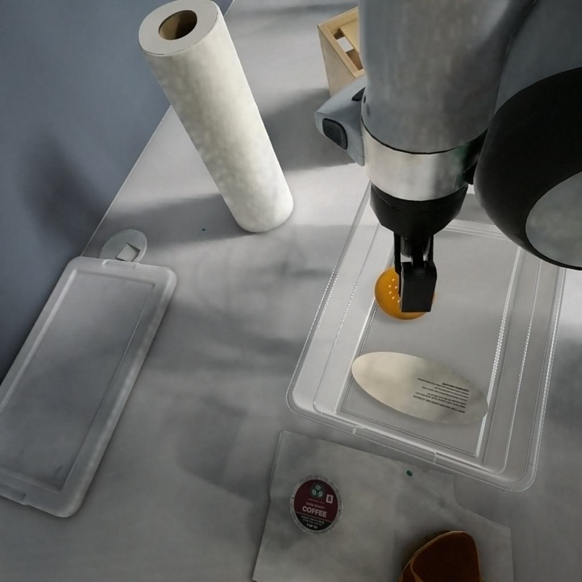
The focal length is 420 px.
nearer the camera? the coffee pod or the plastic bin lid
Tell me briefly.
the coffee pod
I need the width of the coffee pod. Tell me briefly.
Approximately 5.0 centimeters.
